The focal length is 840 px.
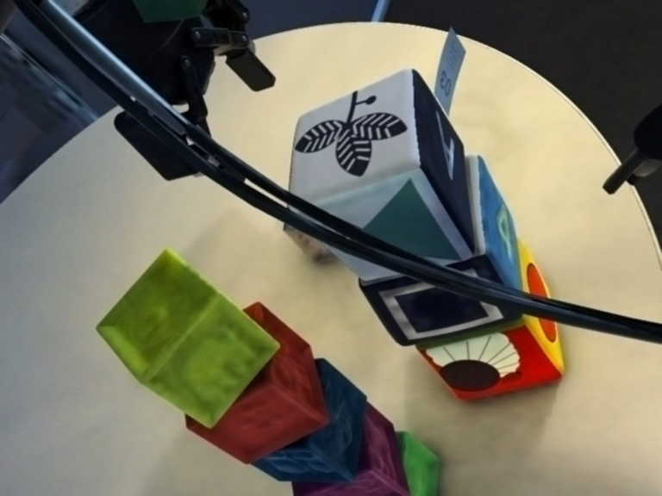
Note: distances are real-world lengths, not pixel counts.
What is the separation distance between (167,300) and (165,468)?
13.80 inches

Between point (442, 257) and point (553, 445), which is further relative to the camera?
point (553, 445)

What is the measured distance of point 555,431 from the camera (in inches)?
21.86

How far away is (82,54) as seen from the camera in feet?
0.995

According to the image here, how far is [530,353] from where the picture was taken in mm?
544

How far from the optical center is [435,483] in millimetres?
574

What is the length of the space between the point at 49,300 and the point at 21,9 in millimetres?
659

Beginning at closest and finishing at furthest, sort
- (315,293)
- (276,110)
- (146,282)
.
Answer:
(146,282) → (315,293) → (276,110)

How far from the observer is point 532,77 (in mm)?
738

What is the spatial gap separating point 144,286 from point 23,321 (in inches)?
22.37

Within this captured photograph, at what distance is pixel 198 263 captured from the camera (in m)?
0.828

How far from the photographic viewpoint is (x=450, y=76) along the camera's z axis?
48.5 centimetres

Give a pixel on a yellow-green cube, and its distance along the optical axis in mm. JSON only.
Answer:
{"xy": [204, 376], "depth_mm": 399}

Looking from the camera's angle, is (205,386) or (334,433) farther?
(334,433)

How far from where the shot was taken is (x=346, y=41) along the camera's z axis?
902 millimetres

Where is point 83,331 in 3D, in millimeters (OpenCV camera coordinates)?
(-255, 86, 860)

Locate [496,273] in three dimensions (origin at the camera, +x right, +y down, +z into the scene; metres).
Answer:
(0.096, 0.015, 0.483)

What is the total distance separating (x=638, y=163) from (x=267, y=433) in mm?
276
